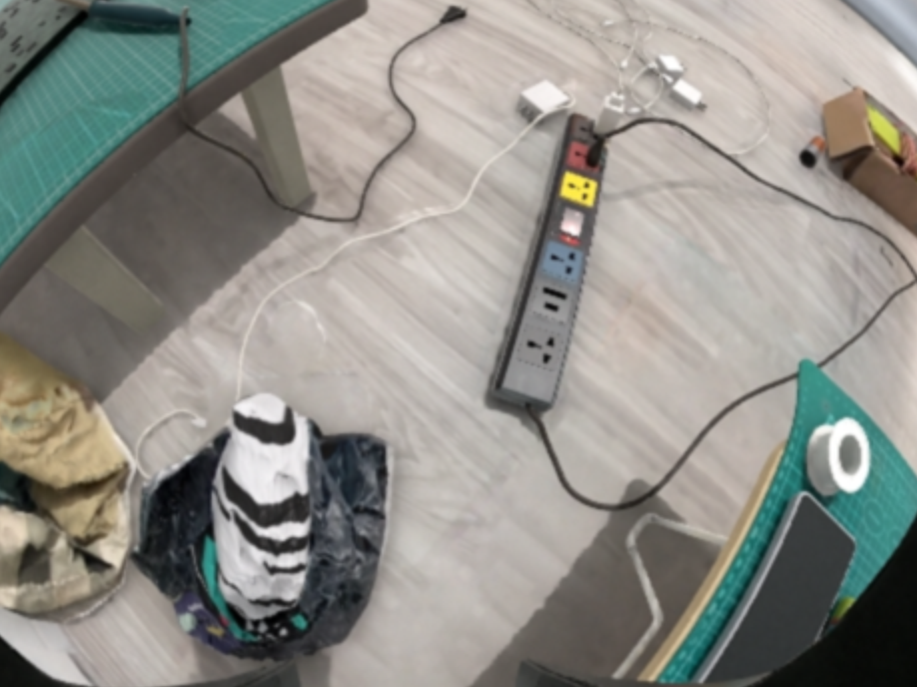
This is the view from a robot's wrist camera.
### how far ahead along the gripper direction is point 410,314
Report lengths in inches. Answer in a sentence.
In the pointing direction, the distance still to close between the jaws and point 410,314 is 16.6 in.

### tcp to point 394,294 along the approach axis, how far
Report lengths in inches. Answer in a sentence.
Along the tool axis, point 394,294 sits beyond the tool tip by 17.0 in.

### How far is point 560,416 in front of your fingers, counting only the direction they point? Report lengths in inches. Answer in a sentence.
The fingertips would draw level with point 560,416 after a forward move of 14.2 in.

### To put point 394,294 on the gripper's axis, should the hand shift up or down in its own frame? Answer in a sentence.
In gripper coordinates, pointing straight at point 394,294 requires the gripper to move up.

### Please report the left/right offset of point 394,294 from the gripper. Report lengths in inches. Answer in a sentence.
The lateral shift required before the jaws line up with point 394,294 is 0.5 in to the left.

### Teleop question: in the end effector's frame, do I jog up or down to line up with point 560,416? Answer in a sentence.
In gripper coordinates, pointing straight at point 560,416 requires the gripper to move down.

